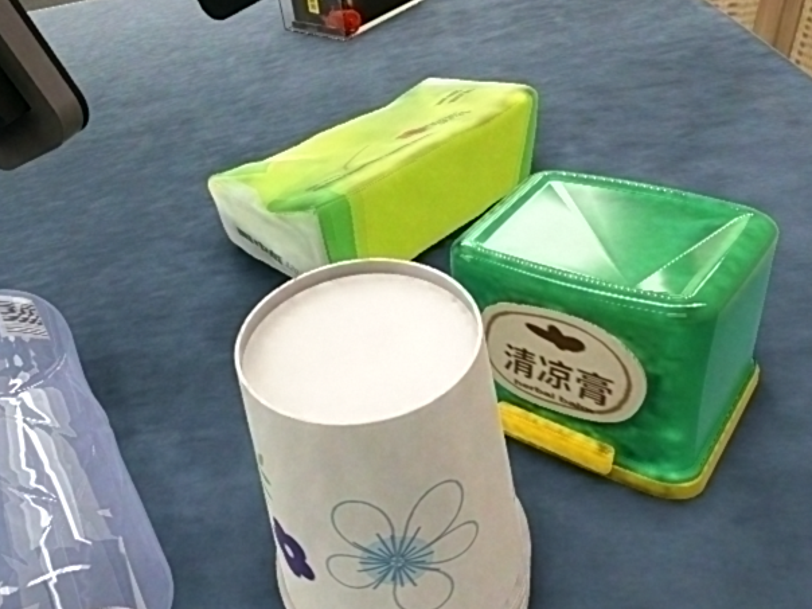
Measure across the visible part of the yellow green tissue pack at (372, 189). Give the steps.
True size ≈ 16.4 cm
Edges: (243, 248), (536, 116)
Size in pixels = sqrt((536 - 243)^2 + (248 - 116)^2) = 321 px
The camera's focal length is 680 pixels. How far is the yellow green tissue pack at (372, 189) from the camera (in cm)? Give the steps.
Depth = focal length * true size / size in pixels = 680 * 16.4 / 321 = 34.7 cm
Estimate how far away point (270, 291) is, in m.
0.334
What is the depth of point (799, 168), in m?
0.333
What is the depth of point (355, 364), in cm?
14.3
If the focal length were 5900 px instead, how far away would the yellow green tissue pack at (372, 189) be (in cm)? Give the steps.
Depth = focal length * true size / size in pixels = 5900 * 16.4 / 321 = 301.4 cm
